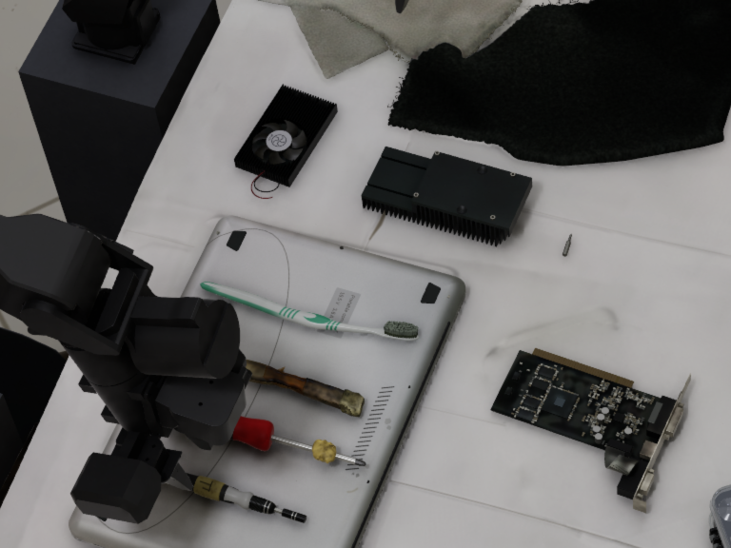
The vector from the black graphics card seen at (601, 408) to the point at (74, 347) has a length of 0.5 m.
Seen from the camera, the point at (518, 433) lies at a depth of 2.0 m.
The estimated depth of the brown stick seen at (311, 386) from the camera is 2.0 m.
The brown stick seen at (311, 386) and the black cloth seen at (575, 114) sit about 0.4 m from each other.
